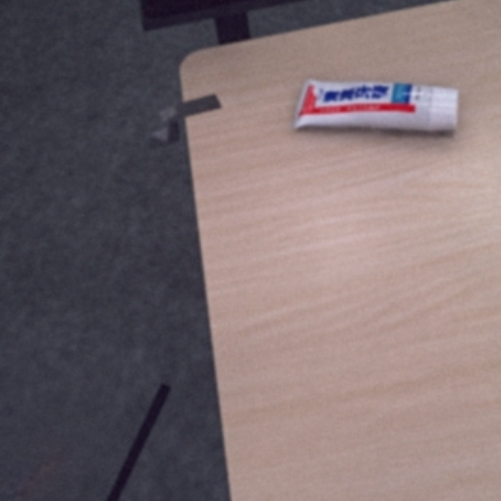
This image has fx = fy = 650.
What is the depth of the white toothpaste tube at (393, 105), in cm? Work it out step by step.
Real size ≈ 15.2 cm
Edges: (298, 104), (458, 106)
Size in the image = √((458 - 298)² + (106 - 104)²) = 160 px
Depth = focal length · real size / size in the image = 650 · 15.2 / 160 = 61.8 cm
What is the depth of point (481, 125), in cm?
61.8
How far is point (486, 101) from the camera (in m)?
0.636
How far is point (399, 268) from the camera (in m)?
0.537
